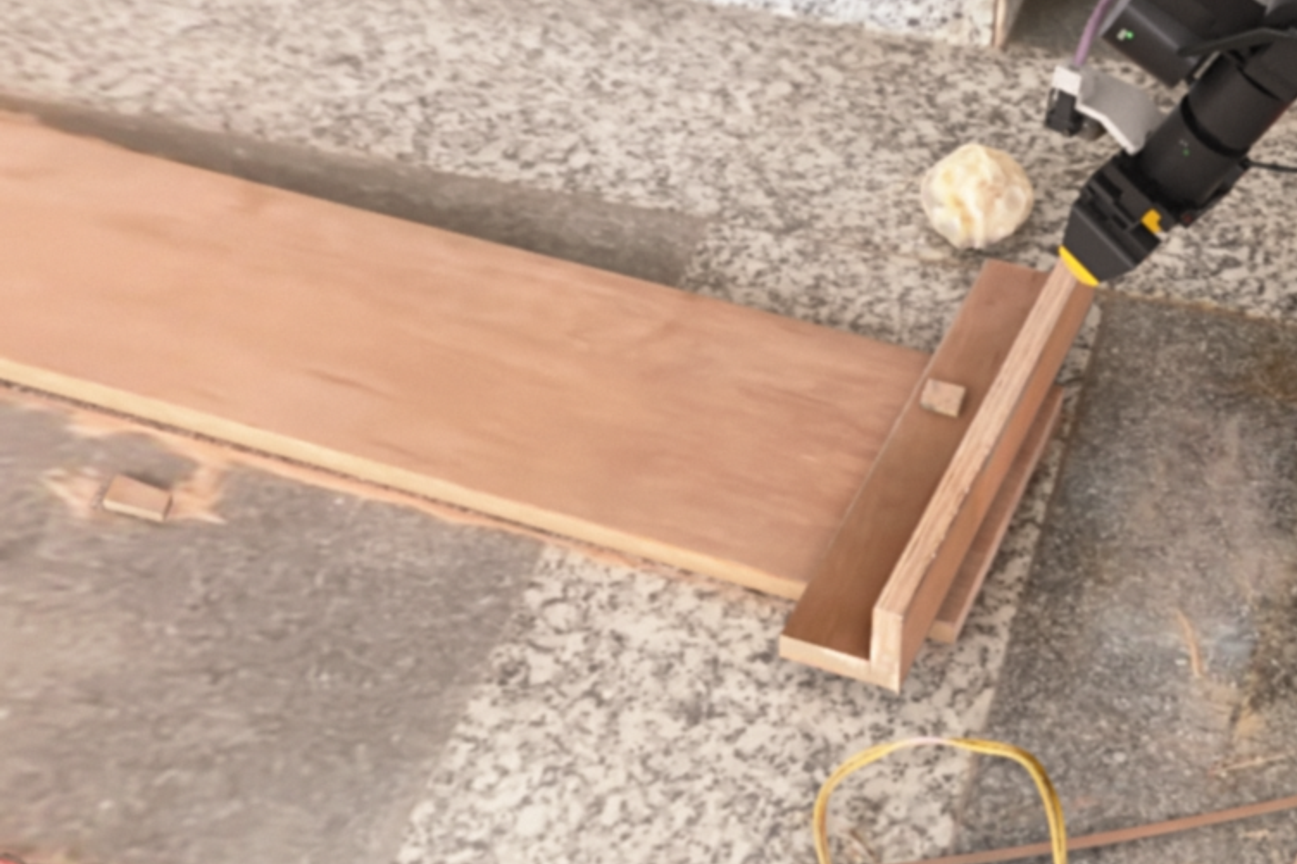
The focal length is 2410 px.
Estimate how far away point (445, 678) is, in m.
1.563
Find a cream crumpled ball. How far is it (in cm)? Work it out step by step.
Position in the image: (992, 180)
Edge pixels: (953, 151), (1000, 238)
Apparent size = sqrt((1000 - 953)**2 + (238 - 151)**2) = 99 px
Actual size ~ 7.8 cm
Depth = focal length * actual size / apparent size = 2410 * 7.8 / 99 = 189.9 cm
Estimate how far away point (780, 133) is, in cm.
203.5
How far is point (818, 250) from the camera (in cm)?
191.5
